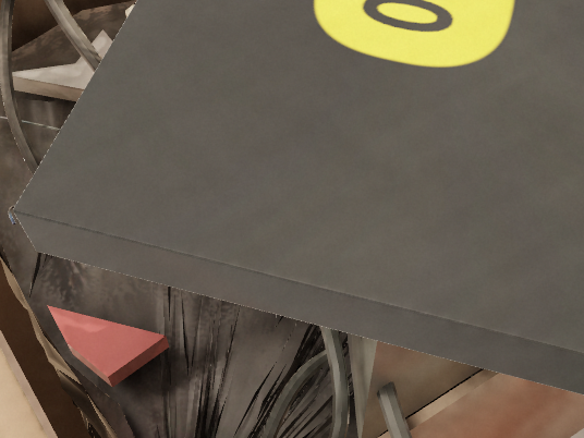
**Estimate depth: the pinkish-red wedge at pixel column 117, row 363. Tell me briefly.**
35.3 cm from the camera.

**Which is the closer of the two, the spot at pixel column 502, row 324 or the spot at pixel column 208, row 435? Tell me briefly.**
Pretty sure it's the spot at pixel column 502, row 324.

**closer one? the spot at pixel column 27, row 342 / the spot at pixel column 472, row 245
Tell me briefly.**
The spot at pixel column 472, row 245, by the look of it.

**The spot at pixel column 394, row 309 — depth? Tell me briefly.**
Estimated at 25.6 cm.

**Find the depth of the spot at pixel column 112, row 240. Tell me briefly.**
The camera is 28.2 cm from the spot at pixel column 112, row 240.

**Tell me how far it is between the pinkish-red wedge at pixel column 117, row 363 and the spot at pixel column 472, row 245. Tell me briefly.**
Estimated: 14.4 cm.

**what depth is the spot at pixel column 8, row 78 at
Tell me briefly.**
I'd estimate 38.6 cm.

